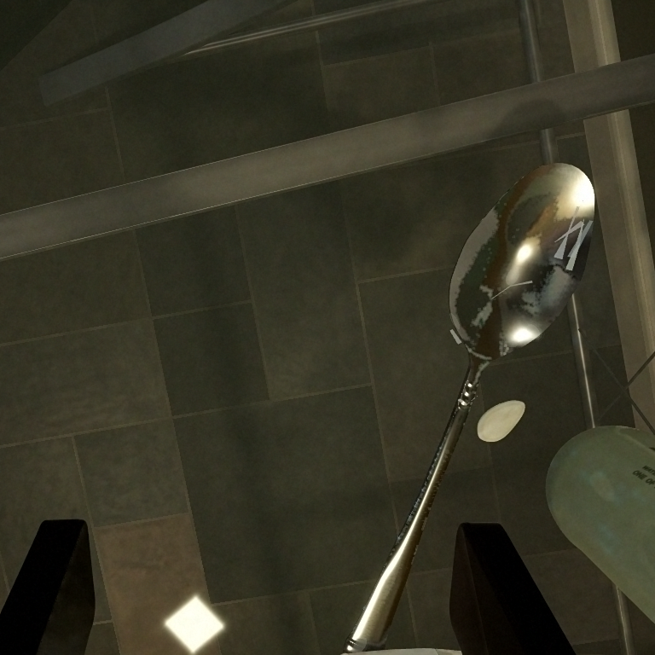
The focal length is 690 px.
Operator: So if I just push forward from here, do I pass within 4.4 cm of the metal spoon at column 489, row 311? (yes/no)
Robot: No
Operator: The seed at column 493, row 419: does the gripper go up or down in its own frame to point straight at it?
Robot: Move the gripper down.
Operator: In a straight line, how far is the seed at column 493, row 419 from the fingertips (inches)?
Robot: 6.1 in away.
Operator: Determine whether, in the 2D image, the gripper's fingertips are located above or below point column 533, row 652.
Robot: In the 2D image, the gripper's fingertips are above point column 533, row 652.
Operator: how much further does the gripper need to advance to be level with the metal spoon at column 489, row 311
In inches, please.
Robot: Looks like 5.3 in.
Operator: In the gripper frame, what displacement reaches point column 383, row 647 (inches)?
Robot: Move the gripper 1.9 in right, 5.3 in down and 4.0 in forward.
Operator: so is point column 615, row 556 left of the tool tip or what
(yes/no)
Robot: No
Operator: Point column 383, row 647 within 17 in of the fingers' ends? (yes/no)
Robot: Yes
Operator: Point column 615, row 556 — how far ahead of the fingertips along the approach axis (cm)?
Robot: Around 6.3 cm forward.
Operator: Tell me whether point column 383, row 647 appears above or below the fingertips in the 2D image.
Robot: Point column 383, row 647 appears below the fingertips in the 2D image.
